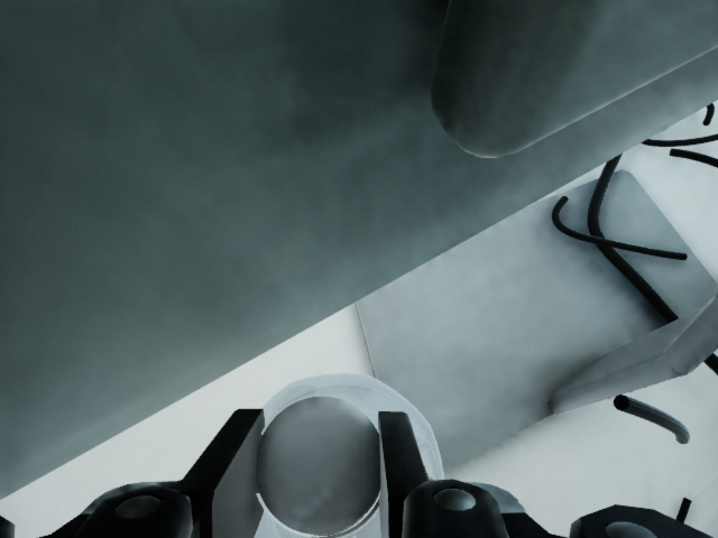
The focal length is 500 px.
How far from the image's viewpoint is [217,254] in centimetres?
12.4

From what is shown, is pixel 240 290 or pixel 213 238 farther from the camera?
pixel 240 290

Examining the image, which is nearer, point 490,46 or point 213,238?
point 490,46

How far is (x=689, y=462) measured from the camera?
30.2 cm

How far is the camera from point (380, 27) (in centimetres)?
8.9

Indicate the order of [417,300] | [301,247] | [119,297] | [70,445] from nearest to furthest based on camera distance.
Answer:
[119,297] < [301,247] < [70,445] < [417,300]

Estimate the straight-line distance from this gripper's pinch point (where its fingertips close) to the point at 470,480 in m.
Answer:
0.219

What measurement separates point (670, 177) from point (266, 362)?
337 mm

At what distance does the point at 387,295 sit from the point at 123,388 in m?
0.197

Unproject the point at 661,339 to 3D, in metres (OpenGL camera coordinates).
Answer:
(0.137, -0.032, -0.227)

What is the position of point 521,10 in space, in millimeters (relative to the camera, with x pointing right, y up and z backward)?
(22, 34, -67)

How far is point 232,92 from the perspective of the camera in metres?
0.083

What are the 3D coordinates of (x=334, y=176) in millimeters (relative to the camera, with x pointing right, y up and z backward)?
(-6, 23, -123)

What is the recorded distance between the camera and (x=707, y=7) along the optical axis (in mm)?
85

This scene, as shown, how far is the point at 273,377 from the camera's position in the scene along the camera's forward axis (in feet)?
1.039

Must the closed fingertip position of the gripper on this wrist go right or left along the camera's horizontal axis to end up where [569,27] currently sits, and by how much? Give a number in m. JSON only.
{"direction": "right", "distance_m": 0.036}

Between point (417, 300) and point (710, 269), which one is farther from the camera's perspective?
point (710, 269)

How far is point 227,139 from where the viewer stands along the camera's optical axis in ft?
0.300

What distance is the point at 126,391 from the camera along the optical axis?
0.550 ft

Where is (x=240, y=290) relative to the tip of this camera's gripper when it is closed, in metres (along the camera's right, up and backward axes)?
(-0.028, 0.034, -0.043)

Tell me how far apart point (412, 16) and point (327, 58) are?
18 millimetres

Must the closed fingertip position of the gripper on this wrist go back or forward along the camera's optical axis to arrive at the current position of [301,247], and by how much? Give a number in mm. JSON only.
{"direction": "forward", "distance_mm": 40}

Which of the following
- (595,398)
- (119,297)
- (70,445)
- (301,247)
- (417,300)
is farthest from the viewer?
(417,300)

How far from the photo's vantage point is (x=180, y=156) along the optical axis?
0.089 metres

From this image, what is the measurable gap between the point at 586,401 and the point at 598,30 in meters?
0.238

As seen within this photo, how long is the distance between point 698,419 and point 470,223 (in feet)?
0.720

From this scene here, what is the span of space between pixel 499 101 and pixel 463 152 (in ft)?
0.238
